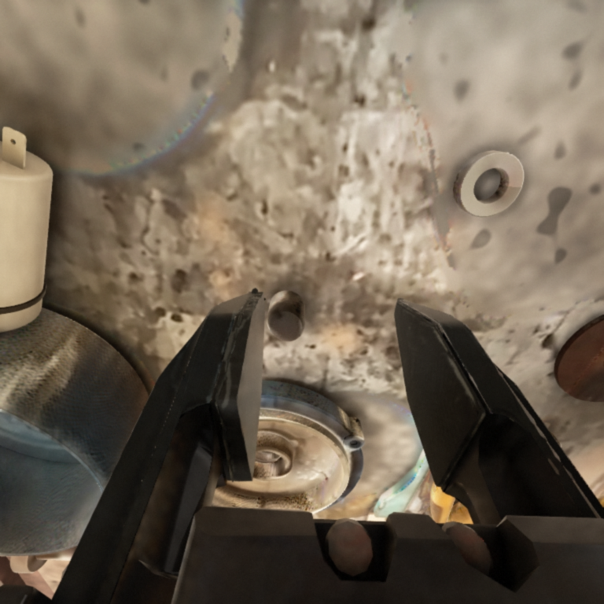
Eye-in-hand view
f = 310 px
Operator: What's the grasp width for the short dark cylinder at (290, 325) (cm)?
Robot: about 1.6 centimeters
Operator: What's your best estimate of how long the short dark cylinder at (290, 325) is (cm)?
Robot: about 2.3 centimeters
